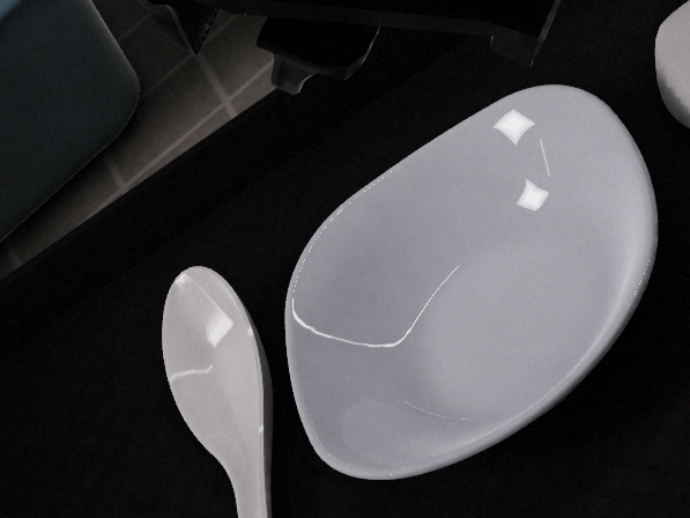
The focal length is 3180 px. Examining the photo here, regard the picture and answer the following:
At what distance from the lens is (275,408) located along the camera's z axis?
99.5cm

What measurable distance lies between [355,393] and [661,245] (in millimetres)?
102

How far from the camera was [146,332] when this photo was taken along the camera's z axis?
41.57 inches

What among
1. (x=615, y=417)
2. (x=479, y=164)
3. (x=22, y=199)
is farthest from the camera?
(x=22, y=199)

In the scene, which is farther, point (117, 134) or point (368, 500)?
point (117, 134)

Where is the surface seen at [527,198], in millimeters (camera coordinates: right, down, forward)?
(56, -18, 967)

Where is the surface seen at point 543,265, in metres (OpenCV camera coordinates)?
(0.060, 0.002, 0.954)

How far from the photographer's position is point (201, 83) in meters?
1.125

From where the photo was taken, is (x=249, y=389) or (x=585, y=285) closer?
(x=585, y=285)

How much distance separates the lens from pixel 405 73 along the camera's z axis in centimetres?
104.8

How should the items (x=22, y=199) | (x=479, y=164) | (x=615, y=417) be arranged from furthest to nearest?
1. (x=22, y=199)
2. (x=479, y=164)
3. (x=615, y=417)

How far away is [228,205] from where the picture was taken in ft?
3.505

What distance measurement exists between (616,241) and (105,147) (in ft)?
0.871

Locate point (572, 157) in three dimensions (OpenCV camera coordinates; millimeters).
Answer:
(68, -30, 951)

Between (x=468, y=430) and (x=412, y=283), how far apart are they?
66mm

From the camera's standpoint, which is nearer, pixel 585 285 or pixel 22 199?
pixel 585 285

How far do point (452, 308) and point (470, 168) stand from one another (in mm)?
44

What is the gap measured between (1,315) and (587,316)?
0.810 feet

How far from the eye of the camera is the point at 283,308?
40.18 inches

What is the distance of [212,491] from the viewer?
0.991 m

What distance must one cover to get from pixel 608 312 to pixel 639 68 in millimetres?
97

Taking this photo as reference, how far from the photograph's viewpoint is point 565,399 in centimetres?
92.2

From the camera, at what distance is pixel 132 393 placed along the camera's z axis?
1.042m
